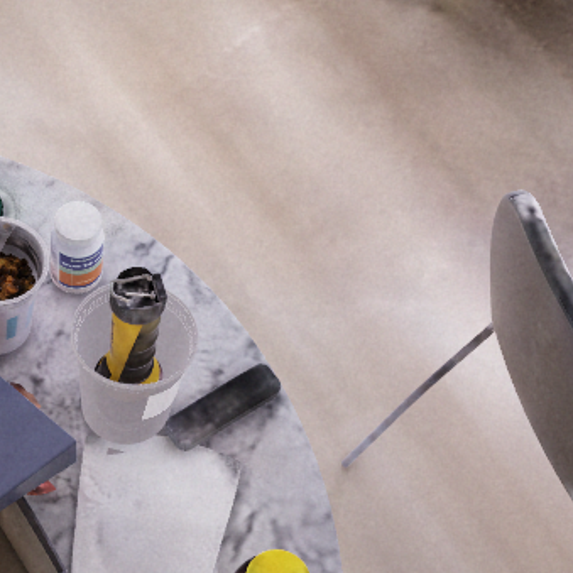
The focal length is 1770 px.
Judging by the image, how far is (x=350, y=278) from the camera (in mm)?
2779

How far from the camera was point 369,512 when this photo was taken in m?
2.571

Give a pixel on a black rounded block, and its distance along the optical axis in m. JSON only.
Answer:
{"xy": [256, 384], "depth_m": 1.780}

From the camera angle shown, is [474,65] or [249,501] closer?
[249,501]

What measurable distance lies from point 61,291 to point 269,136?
3.681ft

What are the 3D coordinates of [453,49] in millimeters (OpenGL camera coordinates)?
(290, 410, -3055)

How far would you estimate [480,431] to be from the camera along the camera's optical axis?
8.742ft

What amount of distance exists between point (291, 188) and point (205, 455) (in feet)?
3.793

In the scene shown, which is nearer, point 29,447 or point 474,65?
point 29,447

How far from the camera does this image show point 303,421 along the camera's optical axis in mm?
2635

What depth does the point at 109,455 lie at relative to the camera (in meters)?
1.738

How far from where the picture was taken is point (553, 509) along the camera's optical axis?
261.2cm

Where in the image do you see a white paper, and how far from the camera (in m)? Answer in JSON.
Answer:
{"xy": [158, 512], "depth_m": 1.707}

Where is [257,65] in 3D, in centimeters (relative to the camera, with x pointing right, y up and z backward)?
(-4.9, 37.3, -298.0)

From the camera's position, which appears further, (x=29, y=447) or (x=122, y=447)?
(x=122, y=447)

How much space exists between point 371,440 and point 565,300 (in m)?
0.742

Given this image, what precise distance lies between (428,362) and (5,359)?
106.0 centimetres

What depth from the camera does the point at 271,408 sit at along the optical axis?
1791 millimetres

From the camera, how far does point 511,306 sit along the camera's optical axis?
2059 mm
